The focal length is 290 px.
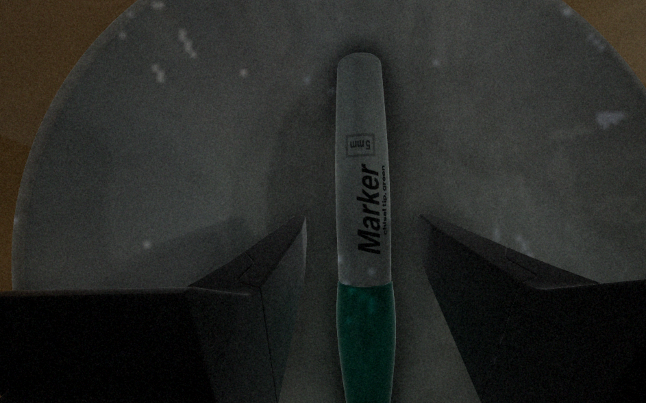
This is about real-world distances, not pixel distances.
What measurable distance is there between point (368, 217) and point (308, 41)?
67 millimetres

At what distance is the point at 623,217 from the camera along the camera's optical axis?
3.43 inches

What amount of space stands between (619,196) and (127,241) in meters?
0.156

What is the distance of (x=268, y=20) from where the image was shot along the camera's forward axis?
95 millimetres

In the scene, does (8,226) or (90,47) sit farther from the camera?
(8,226)

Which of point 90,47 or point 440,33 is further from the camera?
point 440,33

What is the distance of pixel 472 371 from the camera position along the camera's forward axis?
0.241ft

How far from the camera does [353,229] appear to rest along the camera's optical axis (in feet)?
0.335

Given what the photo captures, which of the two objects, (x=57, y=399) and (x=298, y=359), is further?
(x=298, y=359)

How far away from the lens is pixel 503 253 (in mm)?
69

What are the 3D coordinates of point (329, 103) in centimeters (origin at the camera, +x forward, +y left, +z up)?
(13.0, -0.3, 4.3)

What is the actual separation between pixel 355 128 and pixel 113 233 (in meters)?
0.085

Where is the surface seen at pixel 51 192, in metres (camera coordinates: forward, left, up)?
(0.075, 0.067, 0.002)

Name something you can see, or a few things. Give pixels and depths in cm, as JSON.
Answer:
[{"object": "marker", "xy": [370, 265], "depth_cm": 10.1}]

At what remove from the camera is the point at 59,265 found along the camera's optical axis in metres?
0.077

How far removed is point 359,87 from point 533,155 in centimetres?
7.0

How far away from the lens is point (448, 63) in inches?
4.25

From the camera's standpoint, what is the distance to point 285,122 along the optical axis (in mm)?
131
